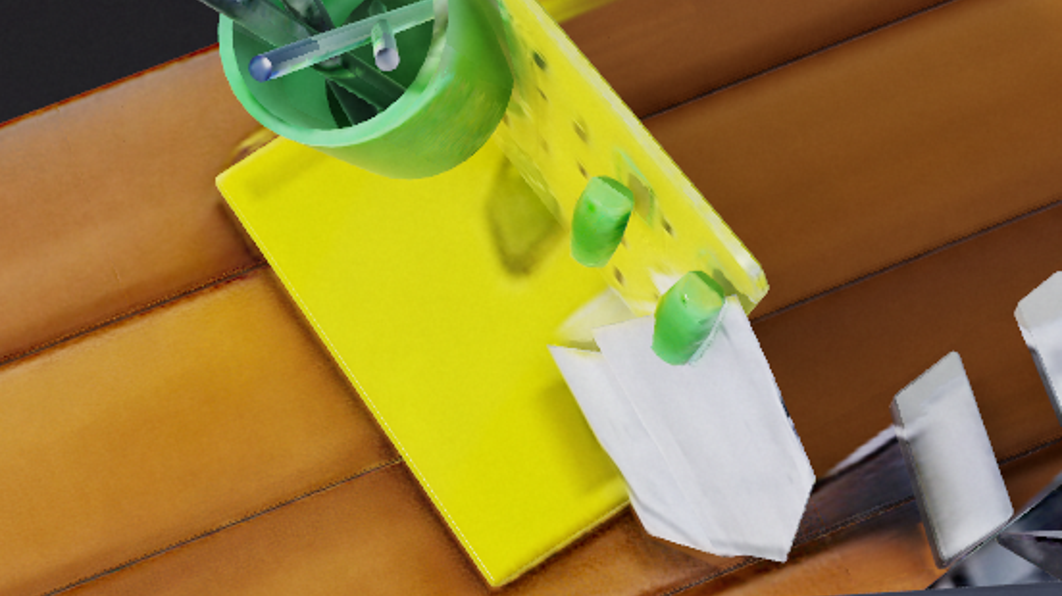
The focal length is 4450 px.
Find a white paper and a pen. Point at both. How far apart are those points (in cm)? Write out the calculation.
White paper: pixel (708, 460), depth ≈ 135.4 cm
Pen: pixel (335, 39), depth ≈ 130.8 cm
Gap in the image plane ≈ 16.8 cm
Depth gap = 135.4 - 130.8 = 4.6 cm
Distance = sqrt(gap in the image plane^2 + depth gap^2) = sqrt(16.8^2 + 4.6^2) = 17.4 cm
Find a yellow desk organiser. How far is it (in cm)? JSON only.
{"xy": [472, 289], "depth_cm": 145.2}
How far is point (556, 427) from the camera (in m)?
1.441
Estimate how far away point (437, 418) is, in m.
1.441
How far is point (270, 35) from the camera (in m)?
1.324
